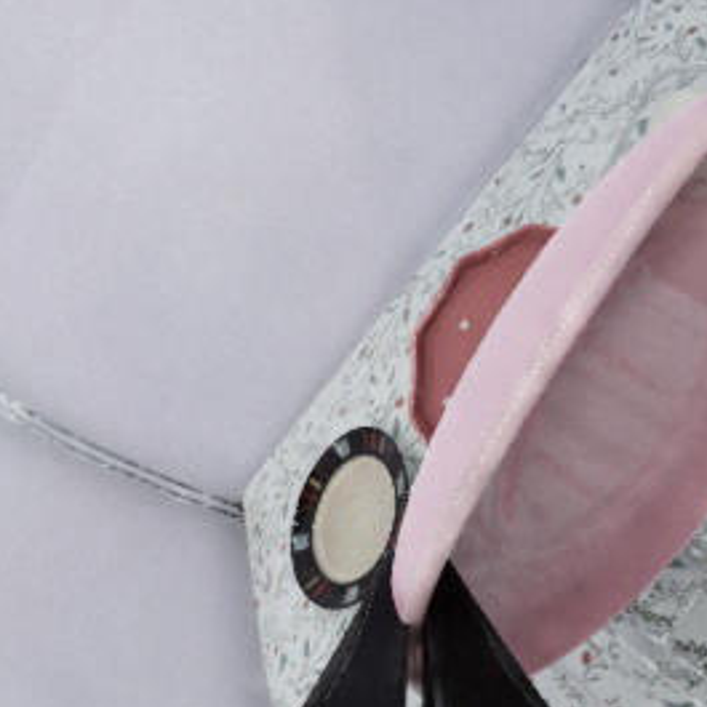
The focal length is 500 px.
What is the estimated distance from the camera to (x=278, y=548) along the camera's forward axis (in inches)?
27.85

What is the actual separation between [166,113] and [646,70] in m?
0.62

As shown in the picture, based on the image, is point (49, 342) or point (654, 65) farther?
point (49, 342)

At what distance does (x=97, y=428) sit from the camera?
78.0 centimetres

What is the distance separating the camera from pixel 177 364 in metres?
0.75

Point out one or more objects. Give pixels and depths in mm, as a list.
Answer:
- pink plate [542, 444]: 118 mm

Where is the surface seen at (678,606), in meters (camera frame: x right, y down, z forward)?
(0.204, 0.181, 0.258)

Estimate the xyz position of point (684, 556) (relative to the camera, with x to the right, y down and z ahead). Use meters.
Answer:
(0.214, 0.149, 0.271)

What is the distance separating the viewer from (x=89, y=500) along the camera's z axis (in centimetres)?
72.4

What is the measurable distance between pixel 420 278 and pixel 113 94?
0.49 metres

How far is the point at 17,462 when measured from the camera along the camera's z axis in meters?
0.67

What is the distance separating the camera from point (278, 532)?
28.60 inches

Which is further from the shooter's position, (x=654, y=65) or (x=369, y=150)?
(x=369, y=150)

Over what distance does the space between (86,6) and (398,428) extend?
0.66m

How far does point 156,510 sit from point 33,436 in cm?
24.3

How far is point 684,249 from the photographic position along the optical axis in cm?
11.0

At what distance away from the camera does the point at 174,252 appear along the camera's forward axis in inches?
26.21

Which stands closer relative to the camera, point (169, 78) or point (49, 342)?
point (169, 78)
